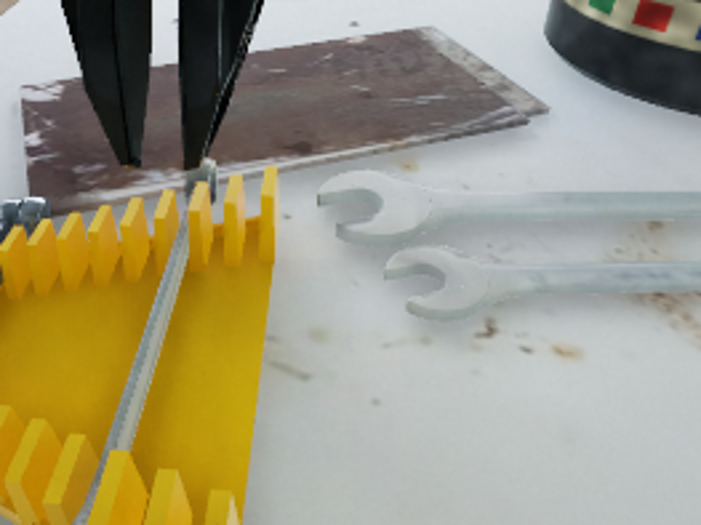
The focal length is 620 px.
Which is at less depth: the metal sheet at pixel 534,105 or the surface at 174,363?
The surface at 174,363

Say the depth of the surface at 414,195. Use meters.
About 0.206m

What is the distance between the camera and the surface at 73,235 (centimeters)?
About 16.3cm

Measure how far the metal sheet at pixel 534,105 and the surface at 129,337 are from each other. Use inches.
About 7.5in

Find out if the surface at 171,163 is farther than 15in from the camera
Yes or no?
No

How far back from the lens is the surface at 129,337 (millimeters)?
About 159mm

